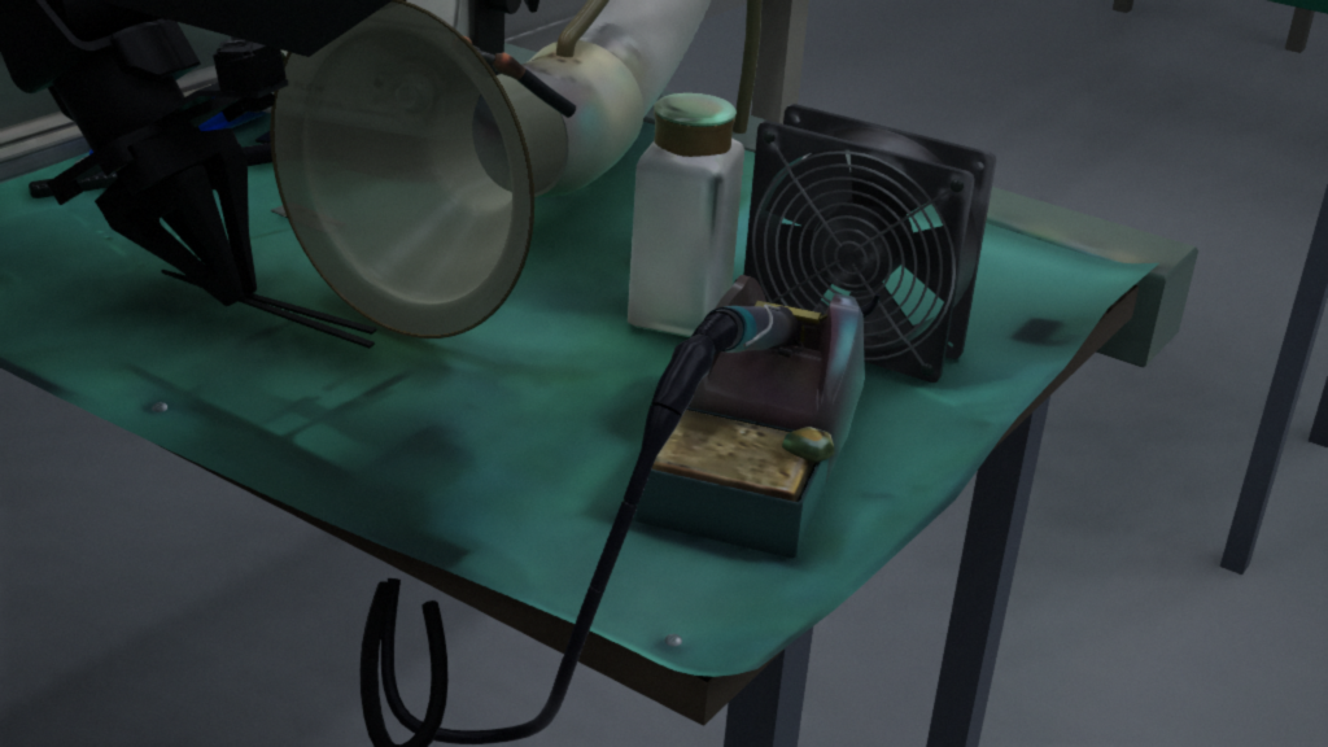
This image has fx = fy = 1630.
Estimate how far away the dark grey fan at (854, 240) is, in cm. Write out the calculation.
Actual size ≈ 12.9 cm
Edges: (749, 215), (977, 271)
Size in the image = √((977 - 749)² + (271 - 215)²) = 235 px
Distance from the camera = focal length × actual size / size in the image = 1630 × 12.9 / 235 = 89.5 cm
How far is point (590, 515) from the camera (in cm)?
76.6
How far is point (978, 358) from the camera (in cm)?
92.8
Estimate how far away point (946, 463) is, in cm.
81.8
